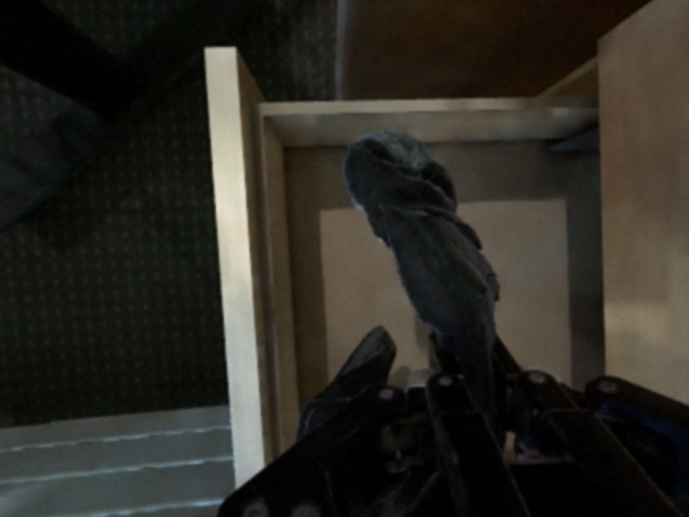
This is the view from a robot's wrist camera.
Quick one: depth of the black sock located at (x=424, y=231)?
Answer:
149mm
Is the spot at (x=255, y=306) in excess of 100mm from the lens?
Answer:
yep
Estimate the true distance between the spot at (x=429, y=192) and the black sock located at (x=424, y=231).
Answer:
29mm
